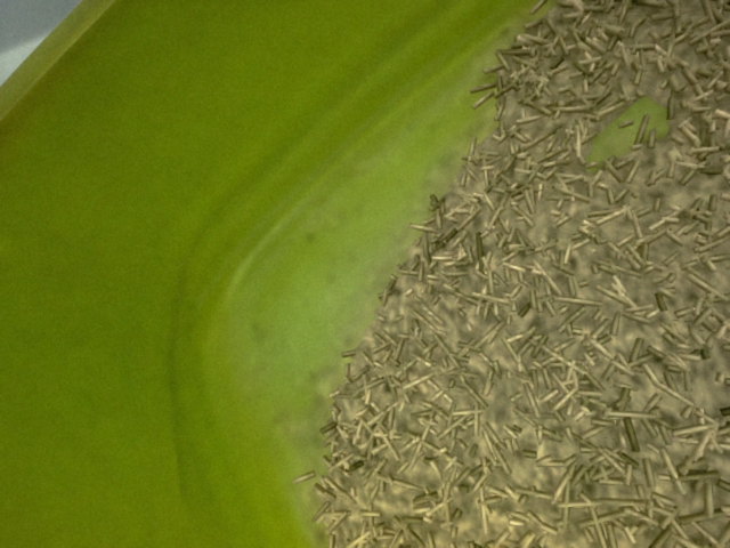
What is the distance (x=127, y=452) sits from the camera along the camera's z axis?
11.9 centimetres

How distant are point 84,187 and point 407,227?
0.314ft

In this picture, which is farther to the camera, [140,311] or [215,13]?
[140,311]

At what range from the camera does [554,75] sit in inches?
5.55

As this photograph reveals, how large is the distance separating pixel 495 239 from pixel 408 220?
2.9cm

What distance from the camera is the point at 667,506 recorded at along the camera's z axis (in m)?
0.104

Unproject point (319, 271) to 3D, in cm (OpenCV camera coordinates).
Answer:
(-1.6, -0.1, 15.2)

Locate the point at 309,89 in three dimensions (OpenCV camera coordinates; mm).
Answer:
(-18, -60, 142)

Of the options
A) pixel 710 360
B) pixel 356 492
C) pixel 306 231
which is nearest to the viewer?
pixel 710 360

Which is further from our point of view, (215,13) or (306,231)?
(306,231)

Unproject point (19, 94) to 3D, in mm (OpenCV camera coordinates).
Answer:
(-79, -41, 99)

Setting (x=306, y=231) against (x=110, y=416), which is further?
(x=306, y=231)

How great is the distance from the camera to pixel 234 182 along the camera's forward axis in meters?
0.150

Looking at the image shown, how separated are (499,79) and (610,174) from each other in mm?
48

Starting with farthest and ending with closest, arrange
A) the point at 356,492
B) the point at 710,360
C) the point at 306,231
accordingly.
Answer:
the point at 306,231 > the point at 356,492 > the point at 710,360

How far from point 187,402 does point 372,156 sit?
0.105 metres

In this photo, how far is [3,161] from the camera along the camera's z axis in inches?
4.10

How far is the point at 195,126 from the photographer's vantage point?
12.8 cm

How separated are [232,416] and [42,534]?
6.0 centimetres

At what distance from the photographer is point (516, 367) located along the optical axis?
122 millimetres

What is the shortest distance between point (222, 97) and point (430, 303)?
0.286ft

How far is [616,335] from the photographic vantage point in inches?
4.56

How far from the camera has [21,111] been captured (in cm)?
10.0
